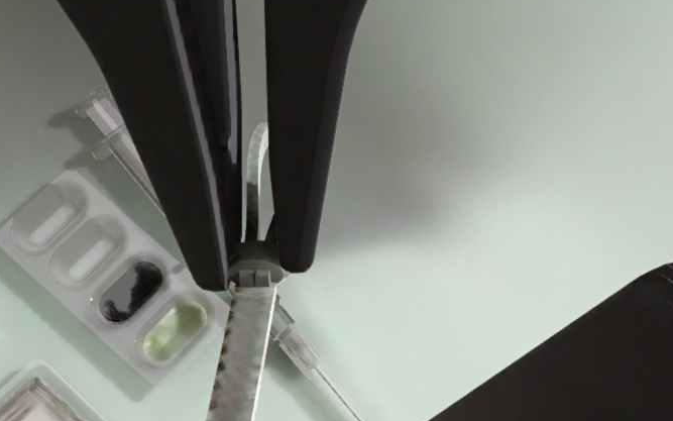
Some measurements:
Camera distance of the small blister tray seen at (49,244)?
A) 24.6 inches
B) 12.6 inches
B) 12.6 inches
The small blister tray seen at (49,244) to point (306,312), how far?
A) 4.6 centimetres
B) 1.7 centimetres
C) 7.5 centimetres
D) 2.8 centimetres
C) 7.5 centimetres
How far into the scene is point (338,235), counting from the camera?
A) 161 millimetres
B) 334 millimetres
B) 334 millimetres
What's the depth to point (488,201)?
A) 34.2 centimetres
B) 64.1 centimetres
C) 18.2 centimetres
A) 34.2 centimetres
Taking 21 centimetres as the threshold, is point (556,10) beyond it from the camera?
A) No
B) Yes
B) Yes
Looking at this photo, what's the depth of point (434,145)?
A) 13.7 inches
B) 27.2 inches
A) 13.7 inches
